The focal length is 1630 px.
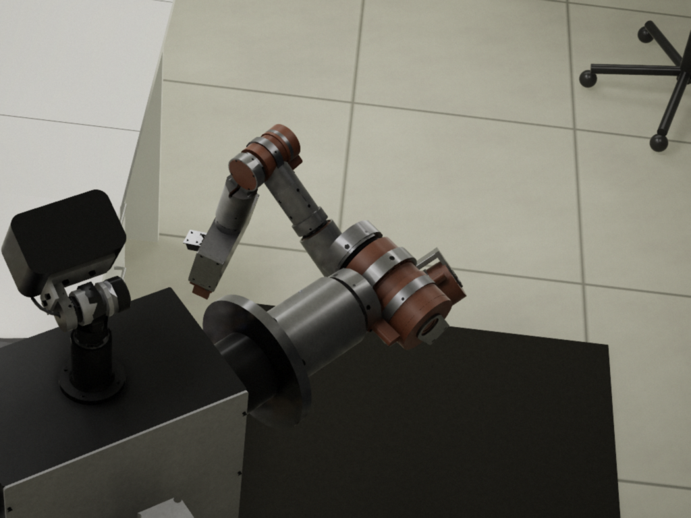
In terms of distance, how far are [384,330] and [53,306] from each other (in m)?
0.482

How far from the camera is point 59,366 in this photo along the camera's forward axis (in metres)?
1.766

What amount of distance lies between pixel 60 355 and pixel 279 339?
249mm

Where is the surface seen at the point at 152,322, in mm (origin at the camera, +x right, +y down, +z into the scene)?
(-217, 71, 1827)

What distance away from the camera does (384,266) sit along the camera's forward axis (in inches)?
78.82

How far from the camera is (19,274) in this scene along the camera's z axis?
166.8 cm

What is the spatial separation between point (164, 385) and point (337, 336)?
0.266 m

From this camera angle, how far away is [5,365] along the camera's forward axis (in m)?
1.760

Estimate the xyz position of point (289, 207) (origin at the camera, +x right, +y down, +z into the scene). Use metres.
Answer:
(-0.080, -0.075, 2.353)

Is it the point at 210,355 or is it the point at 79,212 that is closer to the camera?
the point at 79,212

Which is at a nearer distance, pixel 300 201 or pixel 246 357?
pixel 246 357

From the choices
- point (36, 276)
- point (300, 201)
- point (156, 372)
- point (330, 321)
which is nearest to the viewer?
point (36, 276)

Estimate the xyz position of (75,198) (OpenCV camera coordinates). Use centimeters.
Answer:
(-27.8, -6.2, 167.5)

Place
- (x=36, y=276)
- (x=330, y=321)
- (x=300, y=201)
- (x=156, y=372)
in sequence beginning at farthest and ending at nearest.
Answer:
1. (x=300, y=201)
2. (x=330, y=321)
3. (x=156, y=372)
4. (x=36, y=276)

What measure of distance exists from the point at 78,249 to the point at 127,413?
0.629 ft

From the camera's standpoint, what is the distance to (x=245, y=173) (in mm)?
2324

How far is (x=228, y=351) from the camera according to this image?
188.2cm

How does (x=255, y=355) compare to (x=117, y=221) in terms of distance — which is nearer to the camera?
(x=117, y=221)

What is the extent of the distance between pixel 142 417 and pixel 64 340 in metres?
0.141

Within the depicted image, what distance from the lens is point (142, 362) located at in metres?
1.782

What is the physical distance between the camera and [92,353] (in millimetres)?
1696

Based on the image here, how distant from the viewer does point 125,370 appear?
5.812 ft

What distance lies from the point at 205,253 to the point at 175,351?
62.4cm
